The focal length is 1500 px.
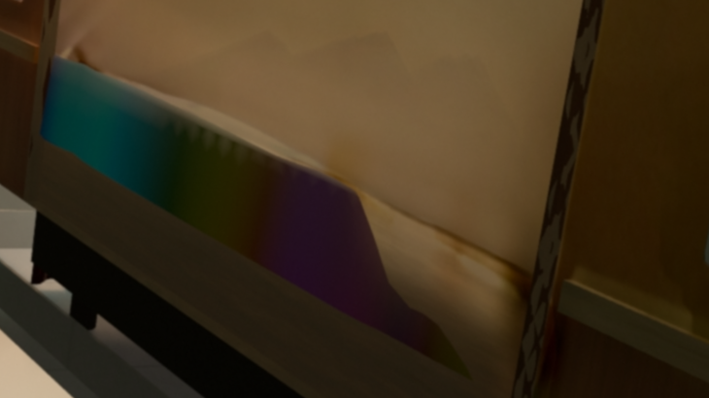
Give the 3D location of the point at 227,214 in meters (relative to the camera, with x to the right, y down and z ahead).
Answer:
(-0.207, 0.025, 2.455)

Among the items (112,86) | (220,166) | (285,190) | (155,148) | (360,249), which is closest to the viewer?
(360,249)

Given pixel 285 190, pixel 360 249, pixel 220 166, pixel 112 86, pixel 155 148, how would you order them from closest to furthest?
pixel 360 249
pixel 285 190
pixel 220 166
pixel 155 148
pixel 112 86

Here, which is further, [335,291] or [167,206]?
[167,206]

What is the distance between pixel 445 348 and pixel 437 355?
0.02 meters

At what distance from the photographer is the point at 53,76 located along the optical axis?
3.12 metres

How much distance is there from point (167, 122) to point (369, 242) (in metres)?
0.68

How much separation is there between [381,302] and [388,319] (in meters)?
0.03

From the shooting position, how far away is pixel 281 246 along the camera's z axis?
7.570 feet

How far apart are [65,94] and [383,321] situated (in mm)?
1227

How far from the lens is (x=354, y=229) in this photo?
84.62 inches

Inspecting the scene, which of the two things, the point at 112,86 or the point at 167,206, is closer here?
the point at 167,206

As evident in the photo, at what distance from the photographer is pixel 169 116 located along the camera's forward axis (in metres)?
2.66

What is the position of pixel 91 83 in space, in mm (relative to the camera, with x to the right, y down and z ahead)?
(-517, -226, 2956)

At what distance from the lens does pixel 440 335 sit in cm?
197.3

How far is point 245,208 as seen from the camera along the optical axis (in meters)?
2.41

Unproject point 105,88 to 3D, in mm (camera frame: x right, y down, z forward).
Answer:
(-480, -213, 2898)

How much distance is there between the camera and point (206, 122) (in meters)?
2.55

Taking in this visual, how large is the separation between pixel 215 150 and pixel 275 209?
0.752ft

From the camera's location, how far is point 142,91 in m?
2.76

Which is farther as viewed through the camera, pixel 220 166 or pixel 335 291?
pixel 220 166

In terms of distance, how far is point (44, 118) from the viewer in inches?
123.82

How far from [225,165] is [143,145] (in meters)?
0.32
